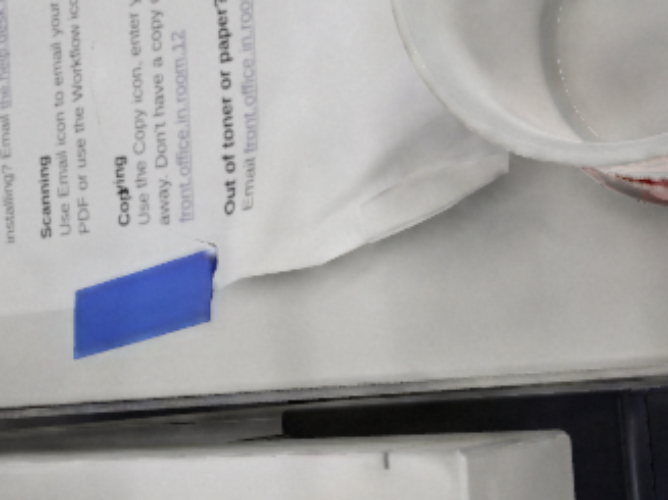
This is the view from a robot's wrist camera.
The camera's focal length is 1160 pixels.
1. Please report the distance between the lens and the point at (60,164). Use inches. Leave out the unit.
16.0
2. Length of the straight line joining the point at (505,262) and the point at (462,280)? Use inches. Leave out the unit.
0.5
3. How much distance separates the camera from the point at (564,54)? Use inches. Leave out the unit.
12.3
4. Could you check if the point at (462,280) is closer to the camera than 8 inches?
no
